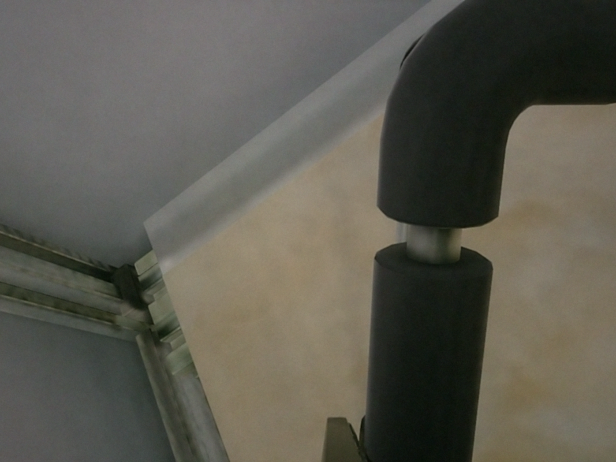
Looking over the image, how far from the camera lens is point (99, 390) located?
0.306 metres

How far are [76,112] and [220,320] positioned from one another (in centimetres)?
10.8

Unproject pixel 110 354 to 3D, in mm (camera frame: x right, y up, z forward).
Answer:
(-112, -70, 333)

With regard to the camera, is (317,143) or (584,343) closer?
(584,343)

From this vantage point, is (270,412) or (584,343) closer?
(584,343)

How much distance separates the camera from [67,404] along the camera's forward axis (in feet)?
0.920

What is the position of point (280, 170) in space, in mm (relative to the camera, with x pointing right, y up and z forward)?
(-13, 29, 279)

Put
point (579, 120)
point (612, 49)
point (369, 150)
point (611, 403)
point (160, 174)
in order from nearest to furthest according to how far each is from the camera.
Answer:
point (612, 49) → point (611, 403) → point (579, 120) → point (369, 150) → point (160, 174)

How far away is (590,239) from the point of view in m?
0.212

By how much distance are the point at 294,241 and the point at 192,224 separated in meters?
0.059

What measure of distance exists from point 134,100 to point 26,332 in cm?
13.0

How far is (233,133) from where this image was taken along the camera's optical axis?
0.284m

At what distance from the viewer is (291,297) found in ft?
0.836

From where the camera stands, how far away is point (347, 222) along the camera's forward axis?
0.255 m

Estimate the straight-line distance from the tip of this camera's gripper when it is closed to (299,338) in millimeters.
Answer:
132

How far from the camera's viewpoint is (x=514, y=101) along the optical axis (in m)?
0.048

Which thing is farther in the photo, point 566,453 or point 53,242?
point 53,242

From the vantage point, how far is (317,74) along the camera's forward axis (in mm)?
278

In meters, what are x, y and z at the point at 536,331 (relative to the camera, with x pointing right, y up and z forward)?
(0.079, -0.035, 0.210)

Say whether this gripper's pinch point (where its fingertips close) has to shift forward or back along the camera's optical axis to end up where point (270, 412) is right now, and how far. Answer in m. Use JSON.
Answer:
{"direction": "forward", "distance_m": 0.126}

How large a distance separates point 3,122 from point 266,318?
0.131 meters

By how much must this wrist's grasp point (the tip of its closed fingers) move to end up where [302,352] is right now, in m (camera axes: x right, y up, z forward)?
(-0.011, -0.015, 0.129)

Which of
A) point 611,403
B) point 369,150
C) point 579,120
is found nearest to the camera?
point 611,403

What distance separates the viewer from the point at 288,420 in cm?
23.8

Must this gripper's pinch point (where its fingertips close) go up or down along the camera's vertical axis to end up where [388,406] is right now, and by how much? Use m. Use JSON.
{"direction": "up", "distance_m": 0.019}

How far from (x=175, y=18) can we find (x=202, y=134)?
0.064 meters

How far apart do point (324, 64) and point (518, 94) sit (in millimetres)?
237
